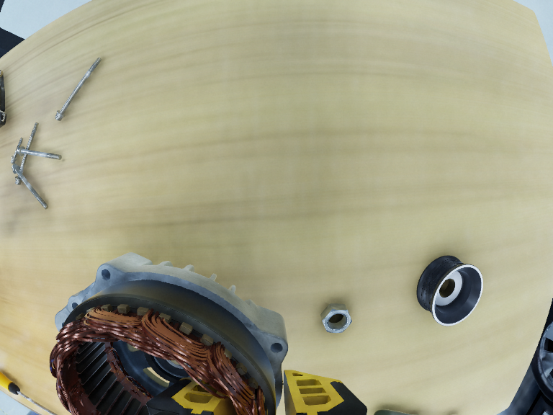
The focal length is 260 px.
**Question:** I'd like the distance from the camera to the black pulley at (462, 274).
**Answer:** 186 mm

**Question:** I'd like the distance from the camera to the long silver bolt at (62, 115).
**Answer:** 179 mm

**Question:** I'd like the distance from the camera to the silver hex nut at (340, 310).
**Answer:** 190 mm

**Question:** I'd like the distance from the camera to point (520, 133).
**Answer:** 181 mm

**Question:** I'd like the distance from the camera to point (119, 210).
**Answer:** 195 mm

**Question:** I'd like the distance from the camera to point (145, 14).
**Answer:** 175 mm

